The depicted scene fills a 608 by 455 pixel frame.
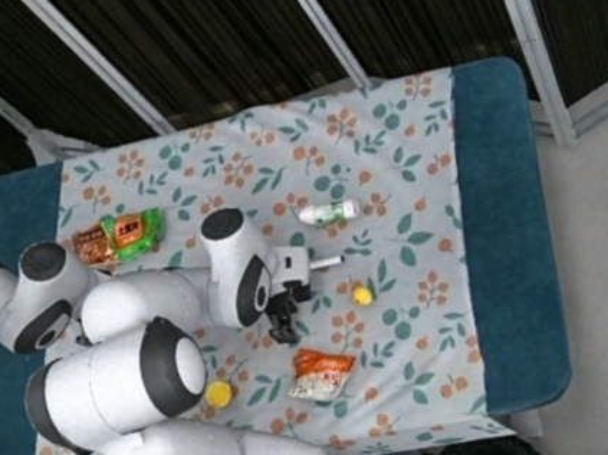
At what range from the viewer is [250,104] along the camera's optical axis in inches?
109.50

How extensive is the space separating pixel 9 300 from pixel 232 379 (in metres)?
0.47

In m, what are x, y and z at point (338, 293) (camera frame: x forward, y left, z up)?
(2.002, -0.064, -0.122)

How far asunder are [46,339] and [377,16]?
108.6 cm

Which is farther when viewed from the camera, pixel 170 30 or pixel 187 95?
pixel 187 95

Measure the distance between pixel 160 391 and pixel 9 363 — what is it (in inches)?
42.50

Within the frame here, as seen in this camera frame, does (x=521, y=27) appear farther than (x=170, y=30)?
No

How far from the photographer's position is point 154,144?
90.50 inches

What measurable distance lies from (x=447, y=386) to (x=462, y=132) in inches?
19.43

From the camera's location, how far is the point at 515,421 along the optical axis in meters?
2.44

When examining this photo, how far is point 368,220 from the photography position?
2.04m

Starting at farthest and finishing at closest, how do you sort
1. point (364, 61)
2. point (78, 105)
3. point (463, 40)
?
point (78, 105)
point (364, 61)
point (463, 40)

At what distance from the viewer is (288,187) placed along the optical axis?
2.13 meters

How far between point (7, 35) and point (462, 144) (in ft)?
3.71

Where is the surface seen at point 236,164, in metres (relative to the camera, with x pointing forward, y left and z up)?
(2.201, 0.136, 0.128)

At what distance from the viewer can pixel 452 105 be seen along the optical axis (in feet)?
6.78

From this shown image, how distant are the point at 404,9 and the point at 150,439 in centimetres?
132.3

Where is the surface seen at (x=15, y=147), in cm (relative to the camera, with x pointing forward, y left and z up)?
(299.0, 77.8, 21.8)

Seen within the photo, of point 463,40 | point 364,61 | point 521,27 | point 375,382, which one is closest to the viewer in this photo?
point 375,382

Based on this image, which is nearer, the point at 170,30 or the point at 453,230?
the point at 453,230

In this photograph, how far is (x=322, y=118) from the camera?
7.101 ft

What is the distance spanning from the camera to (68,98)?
9.162ft

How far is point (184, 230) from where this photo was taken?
2.19m
